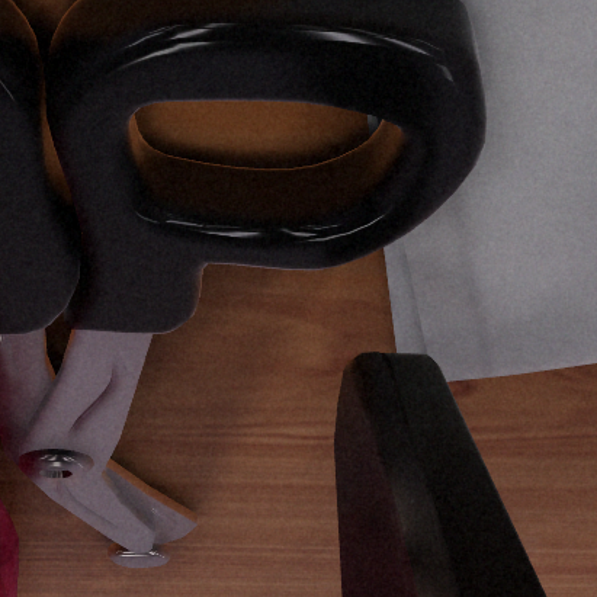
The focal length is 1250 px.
i need the depth for point column 206, row 369
(in centimeters) Use a full sentence.
The z-distance from the camera to point column 206, row 369 is 13.8 centimeters.
what is distance of point column 89, row 349 to the camera
(in centimeters) Use a full sentence.
The camera depth at point column 89, row 349 is 11.8 centimeters.
how far away is point column 577, row 329 from point column 89, row 349
(in centimeters) Use a full sentence.
The actual distance between point column 89, row 349 and point column 577, row 329 is close to 4.6 centimeters.
Point column 376, row 469 is how far from point column 546, row 260 in centimeters? Use a full sentence.
The vector from point column 546, row 260 to point column 376, row 469 has a length of 2.8 centimeters.
